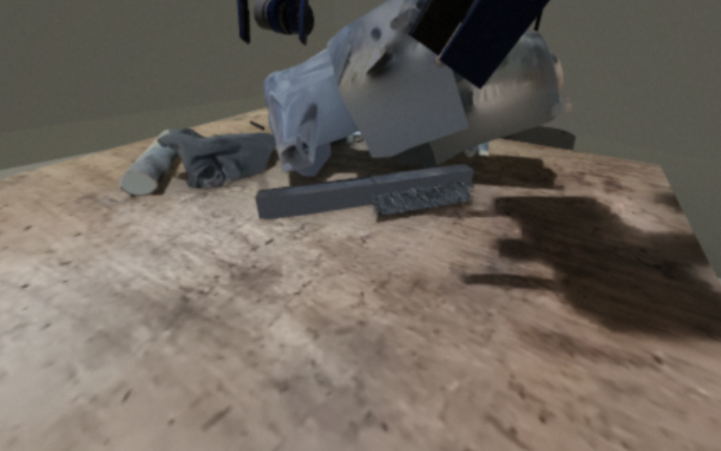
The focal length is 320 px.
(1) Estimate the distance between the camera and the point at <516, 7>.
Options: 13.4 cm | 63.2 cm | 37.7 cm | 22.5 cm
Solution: 13.4 cm
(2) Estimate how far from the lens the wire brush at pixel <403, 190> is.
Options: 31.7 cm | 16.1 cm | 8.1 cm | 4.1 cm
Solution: 31.7 cm
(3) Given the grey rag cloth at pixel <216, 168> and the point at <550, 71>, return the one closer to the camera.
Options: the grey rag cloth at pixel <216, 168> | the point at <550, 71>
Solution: the point at <550, 71>
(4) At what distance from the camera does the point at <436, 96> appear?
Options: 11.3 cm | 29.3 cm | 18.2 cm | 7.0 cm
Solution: 29.3 cm
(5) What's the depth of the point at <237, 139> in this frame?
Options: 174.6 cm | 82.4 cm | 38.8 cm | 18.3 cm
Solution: 38.8 cm
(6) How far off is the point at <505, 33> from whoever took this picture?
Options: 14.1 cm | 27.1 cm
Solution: 14.1 cm
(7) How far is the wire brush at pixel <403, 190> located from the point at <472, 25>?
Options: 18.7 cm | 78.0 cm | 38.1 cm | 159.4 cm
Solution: 18.7 cm
